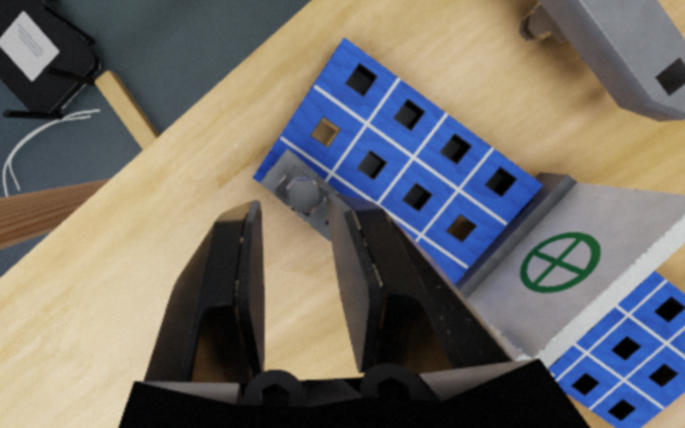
Input: I need to know: is the patrol boat at pixel (285, 183) nearer the camera than the router at pixel (16, 27) is? Return a boolean.
Output: True
Input: Do you think the surface at (201, 0) or the surface at (639, 192) is closer to the camera?
Output: The surface at (639, 192).
Input: i need the depth for the screen at pixel (579, 245)
Output: 12.8 centimetres.
Input: closest to cam between the surface at (607, 77) and the surface at (549, 397)?
Output: The surface at (549, 397).
Input: From where this photo was taken, how far away is the surface at (51, 398)?
Output: 13.6 centimetres.
Input: Report the depth value at the surface at (555, 17).
Output: 12.6 centimetres.
